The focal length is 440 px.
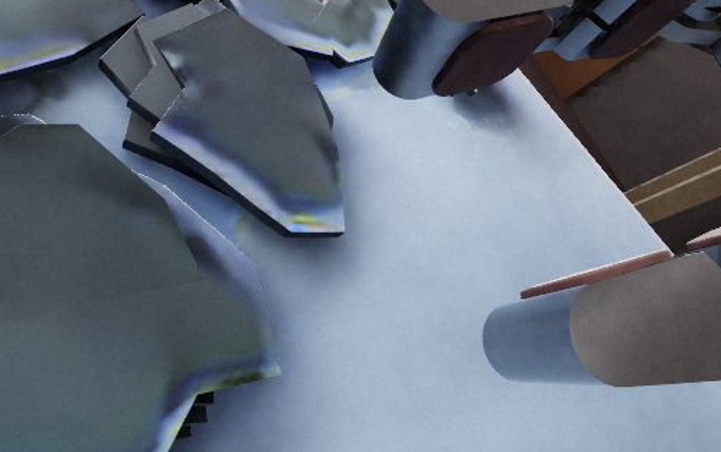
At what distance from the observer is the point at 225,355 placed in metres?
0.102

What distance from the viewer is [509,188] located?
0.221 m

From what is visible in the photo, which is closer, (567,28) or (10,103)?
(10,103)

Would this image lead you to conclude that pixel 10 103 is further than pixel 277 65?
No

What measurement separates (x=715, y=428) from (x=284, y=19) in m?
0.283

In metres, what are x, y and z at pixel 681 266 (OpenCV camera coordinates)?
(0.073, 0.009, 0.100)

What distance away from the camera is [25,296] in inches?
3.38

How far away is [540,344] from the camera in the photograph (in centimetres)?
9.5

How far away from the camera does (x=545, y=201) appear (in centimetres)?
23.7

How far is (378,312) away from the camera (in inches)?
5.97

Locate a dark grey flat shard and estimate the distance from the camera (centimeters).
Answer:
(283, 155), 14.0 centimeters

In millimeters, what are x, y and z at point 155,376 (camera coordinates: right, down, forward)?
(-42, 31, 91)

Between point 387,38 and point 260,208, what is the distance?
0.195 ft

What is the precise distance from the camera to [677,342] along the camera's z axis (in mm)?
93

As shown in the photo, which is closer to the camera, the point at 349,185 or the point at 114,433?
the point at 114,433

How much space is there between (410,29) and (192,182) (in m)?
0.078

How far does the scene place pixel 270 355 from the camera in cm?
10.9
